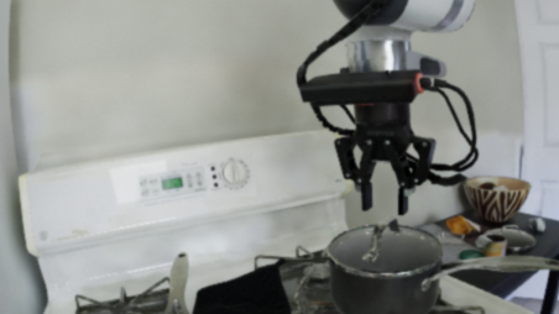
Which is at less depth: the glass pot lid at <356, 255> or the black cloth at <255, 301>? The glass pot lid.
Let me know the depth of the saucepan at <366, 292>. 428 millimetres.
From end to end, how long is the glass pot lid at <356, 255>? 168 millimetres.
